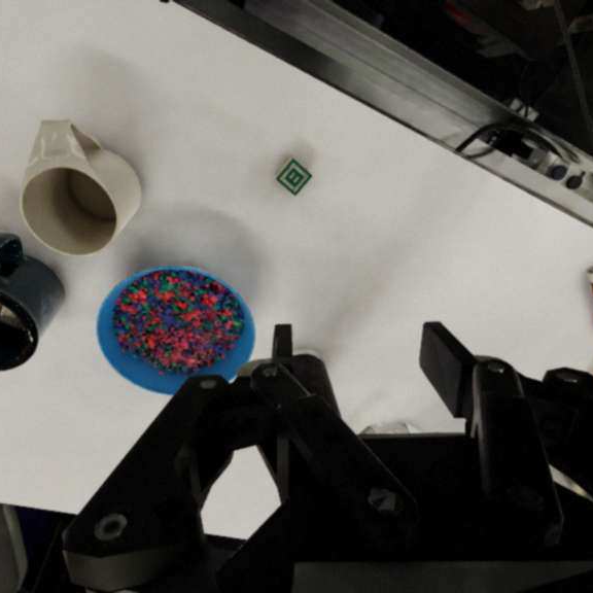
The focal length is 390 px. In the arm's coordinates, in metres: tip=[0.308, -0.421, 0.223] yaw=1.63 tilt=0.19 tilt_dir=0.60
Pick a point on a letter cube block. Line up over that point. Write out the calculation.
Letter cube block: at (289, 169)
Where the gripper would land: (286, 187)
Error right in the image ≈ 0.004 m
Error up in the image ≈ 0.019 m
Image right, in the arm's axes = (cos(yaw), sin(yaw)) = (cos(1.63), sin(1.63)) = (-0.059, 0.998)
Image up, in the arm's axes = (-sin(yaw), cos(yaw)) = (-0.998, -0.059)
Move = error right * image right + error up * image up = 0.004 * (-0.059, 0.998) + 0.019 * (-0.998, -0.059) = (-0.019, 0.003) m
Target = tip + move = (0.308, -0.421) + (-0.019, 0.003) = (0.289, -0.418) m
Length of the move = sqrt((-0.019)^2 + 0.003^2) = 0.019 m
Lined up to begin with (within 0.02 m)? 0.019 < 0.02, so yes
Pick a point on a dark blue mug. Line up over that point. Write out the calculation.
Dark blue mug: at (25, 275)
Where the gripper would land: (286, 187)
Error right in the image ≈ -0.284 m
Error up in the image ≈ -0.080 m
Image right, in the arm's axes = (cos(yaw), sin(yaw)) = (cos(1.63), sin(1.63)) = (-0.059, 0.998)
Image up, in the arm's axes = (-sin(yaw), cos(yaw)) = (-0.998, -0.059)
Move = error right * image right + error up * image up = -0.284 * (-0.059, 0.998) + (-0.080) * (-0.998, -0.059) = (0.097, -0.279) m
Target = tip + move = (0.308, -0.421) + (0.097, -0.279) = (0.405, -0.700) m
Length of the move = sqrt(0.097^2 + (-0.279)^2) = 0.295 m
Lined up to begin with (within 0.02 m)? 0.295 >= 0.02, so no
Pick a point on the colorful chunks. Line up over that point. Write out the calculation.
Colorful chunks: at (221, 298)
Where the gripper would land: (286, 187)
Error right in the image ≈ -0.078 m
Error up in the image ≈ -0.119 m
Image right, in the arm's axes = (cos(yaw), sin(yaw)) = (cos(1.63), sin(1.63)) = (-0.059, 0.998)
Image up, in the arm's axes = (-sin(yaw), cos(yaw)) = (-0.998, -0.059)
Move = error right * image right + error up * image up = -0.078 * (-0.059, 0.998) + (-0.119) * (-0.998, -0.059) = (0.123, -0.071) m
Target = tip + move = (0.308, -0.421) + (0.123, -0.071) = (0.431, -0.492) m
Length of the move = sqrt(0.123^2 + (-0.071)^2) = 0.142 m
Lined up to begin with (within 0.02 m)? 0.142 >= 0.02, so no
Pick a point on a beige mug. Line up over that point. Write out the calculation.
Beige mug: at (62, 172)
Where the gripper would land: (286, 187)
Error right in the image ≈ -0.226 m
Error up in the image ≈ 0.021 m
Image right, in the arm's axes = (cos(yaw), sin(yaw)) = (cos(1.63), sin(1.63)) = (-0.059, 0.998)
Image up, in the arm's axes = (-sin(yaw), cos(yaw)) = (-0.998, -0.059)
Move = error right * image right + error up * image up = -0.226 * (-0.059, 0.998) + 0.021 * (-0.998, -0.059) = (-0.008, -0.227) m
Target = tip + move = (0.308, -0.421) + (-0.008, -0.227) = (0.300, -0.648) m
Length of the move = sqrt((-0.008)^2 + (-0.227)^2) = 0.227 m
Lined up to begin with (within 0.02 m)? 0.227 >= 0.02, so no
